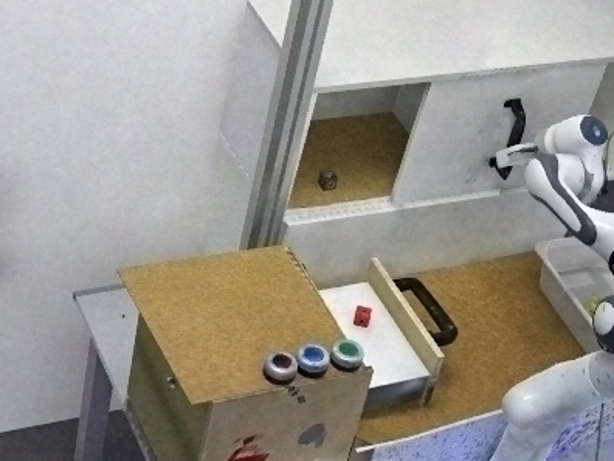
Q: In terms of distance to the camera, which is greater: pixel (273,137) or pixel (335,143)?
A: Pixel (335,143).
Q: Give me the direct distance from pixel (172,365) to pixel (335,143).
A: 0.88 m.
Q: Depth estimate for pixel (388,188), please.
A: 3.74 m.
Q: How far away from the viewer does pixel (372,381) sit?
A: 3.43 m.
